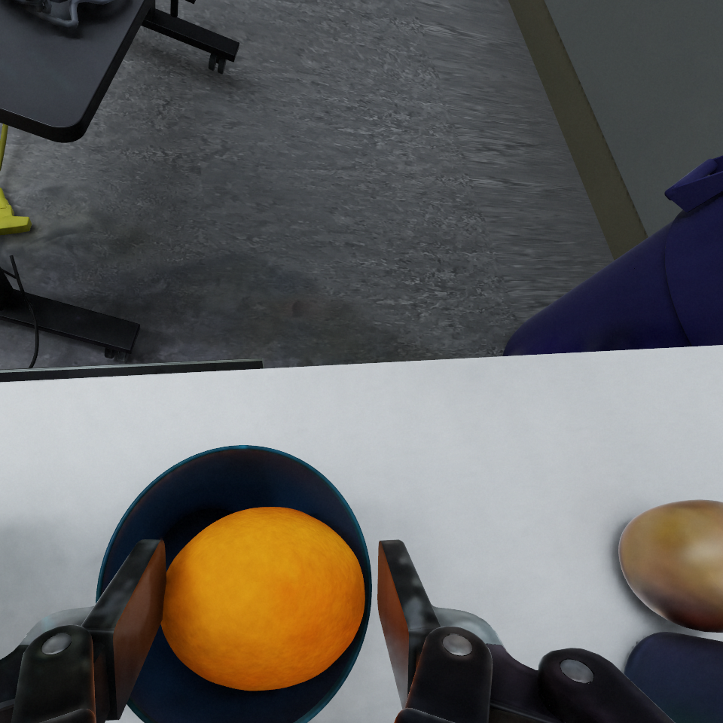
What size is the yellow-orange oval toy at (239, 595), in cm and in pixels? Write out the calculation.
True size ~ 5.5 cm
Edges: (165, 587), (363, 610)
Size in the image = sqrt((363 - 165)**2 + (610 - 587)**2) = 199 px
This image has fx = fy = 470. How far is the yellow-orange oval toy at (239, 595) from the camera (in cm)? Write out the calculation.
Distance from the camera = focal length * true size / size in the image = 470 * 5.5 / 199 = 13.0 cm
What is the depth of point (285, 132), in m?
1.49
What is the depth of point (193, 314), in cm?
118.9
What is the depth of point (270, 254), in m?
1.31
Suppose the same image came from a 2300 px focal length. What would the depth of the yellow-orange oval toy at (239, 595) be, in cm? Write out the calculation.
Distance from the camera = focal length * true size / size in the image = 2300 * 5.5 / 199 = 63.6 cm
